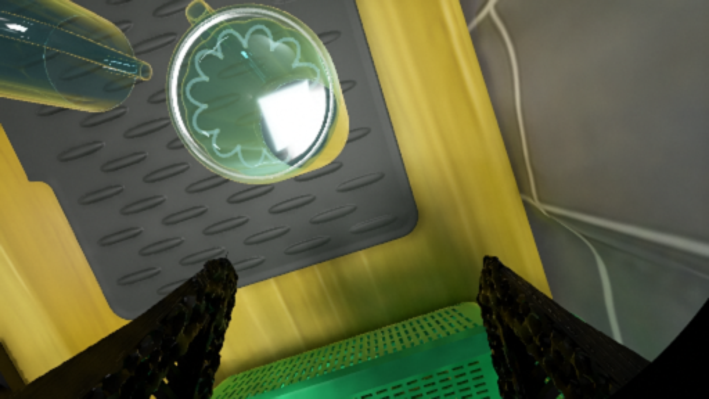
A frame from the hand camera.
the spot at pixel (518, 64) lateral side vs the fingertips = Right.
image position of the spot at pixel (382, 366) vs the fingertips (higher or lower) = Lower.
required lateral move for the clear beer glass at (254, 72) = Left.
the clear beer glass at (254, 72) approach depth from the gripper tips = 0.056 metres.
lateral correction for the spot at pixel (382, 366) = Right by 0.017 metres.
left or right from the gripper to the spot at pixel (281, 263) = Left.
